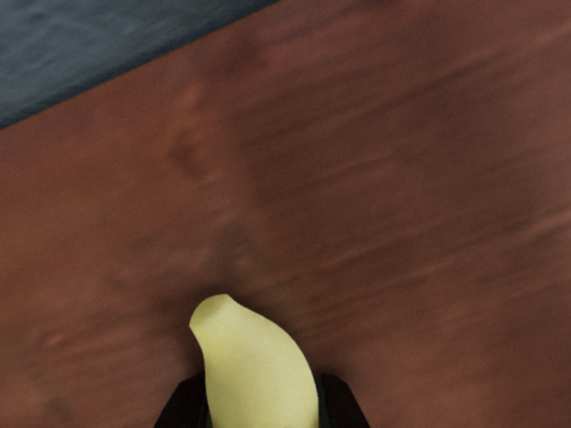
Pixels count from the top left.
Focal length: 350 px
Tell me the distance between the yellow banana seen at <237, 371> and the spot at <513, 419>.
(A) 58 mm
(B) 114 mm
B
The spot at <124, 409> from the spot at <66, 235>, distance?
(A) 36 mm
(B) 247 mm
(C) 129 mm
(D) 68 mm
D
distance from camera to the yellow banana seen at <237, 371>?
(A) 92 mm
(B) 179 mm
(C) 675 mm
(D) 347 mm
A
